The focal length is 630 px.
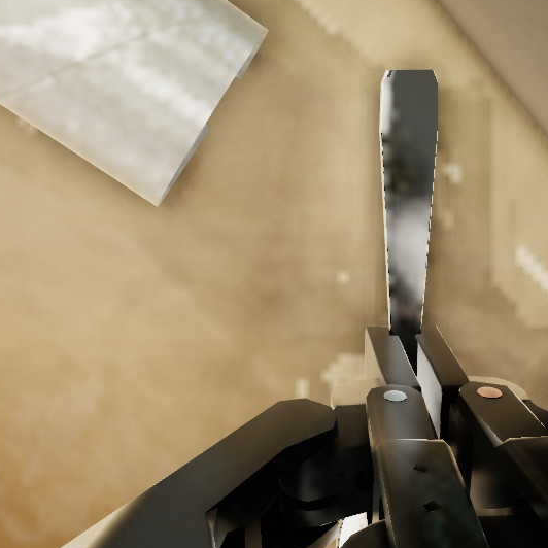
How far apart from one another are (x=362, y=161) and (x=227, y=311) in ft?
0.184

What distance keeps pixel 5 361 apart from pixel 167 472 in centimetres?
5.8

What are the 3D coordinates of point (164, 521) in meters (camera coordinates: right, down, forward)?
(-0.016, 0.035, 0.090)

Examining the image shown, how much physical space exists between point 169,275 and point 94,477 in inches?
2.77

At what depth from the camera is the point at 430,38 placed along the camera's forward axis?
0.159m

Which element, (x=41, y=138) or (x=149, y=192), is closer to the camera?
(x=149, y=192)

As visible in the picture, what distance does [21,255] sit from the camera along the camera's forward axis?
0.176 meters

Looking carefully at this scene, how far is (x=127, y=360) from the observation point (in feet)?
0.604

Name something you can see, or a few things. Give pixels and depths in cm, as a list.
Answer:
- metal utensil (413,115): 14.9 cm

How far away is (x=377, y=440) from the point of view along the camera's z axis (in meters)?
0.109

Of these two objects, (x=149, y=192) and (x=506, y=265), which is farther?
(x=506, y=265)

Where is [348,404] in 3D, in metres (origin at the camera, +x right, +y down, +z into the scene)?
(0.016, 0.028, 0.133)

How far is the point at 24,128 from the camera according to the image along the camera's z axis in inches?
6.53

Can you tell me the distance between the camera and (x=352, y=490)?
11.9 cm

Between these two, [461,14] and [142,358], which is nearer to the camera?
[461,14]

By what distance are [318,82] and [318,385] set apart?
85 millimetres

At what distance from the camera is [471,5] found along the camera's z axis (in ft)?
0.454

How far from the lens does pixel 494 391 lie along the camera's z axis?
0.123 meters
